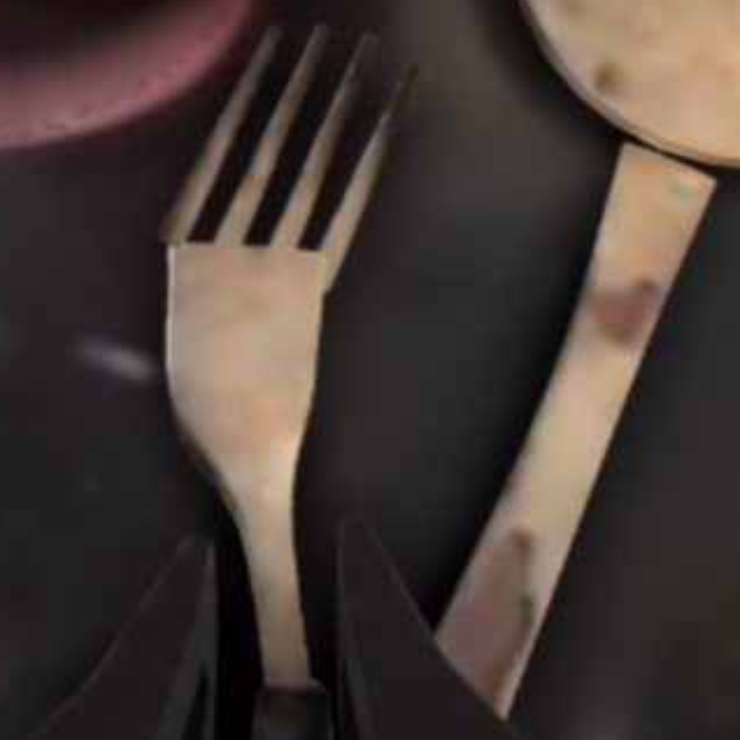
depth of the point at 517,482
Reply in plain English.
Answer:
0.14 metres from the camera.
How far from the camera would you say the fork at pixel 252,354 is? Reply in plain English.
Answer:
0.15 metres, roughly.
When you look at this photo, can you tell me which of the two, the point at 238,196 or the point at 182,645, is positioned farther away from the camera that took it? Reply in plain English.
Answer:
The point at 238,196 is the more distant one.
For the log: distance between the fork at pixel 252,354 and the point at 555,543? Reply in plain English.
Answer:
My estimate is 0.05 metres.
